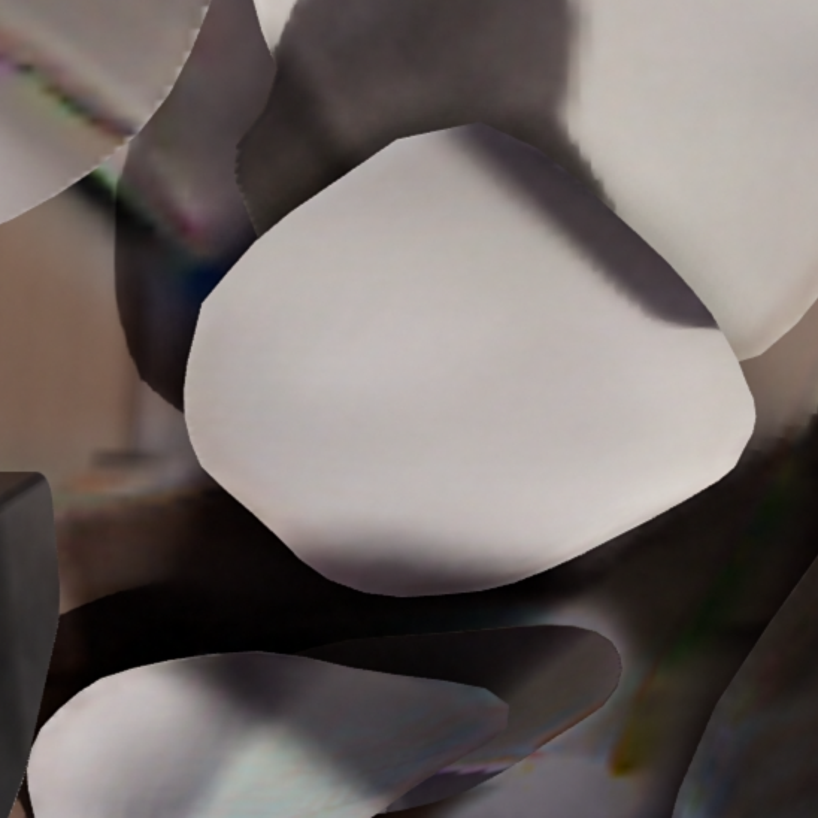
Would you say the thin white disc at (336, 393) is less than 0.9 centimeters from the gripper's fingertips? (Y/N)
N
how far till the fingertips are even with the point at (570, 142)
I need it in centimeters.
Approx. 2.0 centimeters.
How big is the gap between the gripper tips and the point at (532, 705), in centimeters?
5.8 centimeters from the fingertips.
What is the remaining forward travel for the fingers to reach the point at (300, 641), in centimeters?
About 3.7 centimeters, forward only.
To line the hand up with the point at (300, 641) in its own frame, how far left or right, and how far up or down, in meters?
Move 0.013 meters left and 0.033 meters down.
